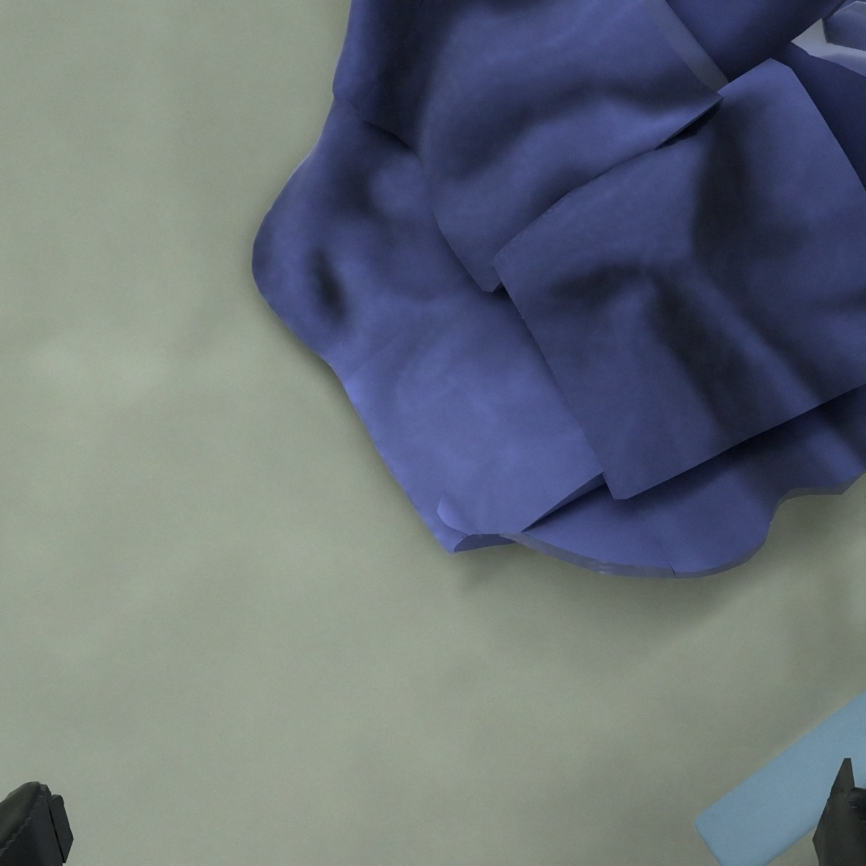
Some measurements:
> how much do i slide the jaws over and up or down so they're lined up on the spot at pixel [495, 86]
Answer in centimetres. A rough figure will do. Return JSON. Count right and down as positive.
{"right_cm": 1, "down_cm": -8}
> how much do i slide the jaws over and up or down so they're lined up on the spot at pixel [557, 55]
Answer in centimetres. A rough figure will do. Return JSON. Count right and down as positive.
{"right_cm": 2, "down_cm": -8}
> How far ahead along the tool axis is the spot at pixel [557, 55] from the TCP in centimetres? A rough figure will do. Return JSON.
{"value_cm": 11}
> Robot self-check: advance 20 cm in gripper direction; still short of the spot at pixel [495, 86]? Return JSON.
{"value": false}
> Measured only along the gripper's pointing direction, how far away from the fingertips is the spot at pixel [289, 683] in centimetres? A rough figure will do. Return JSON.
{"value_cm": 11}
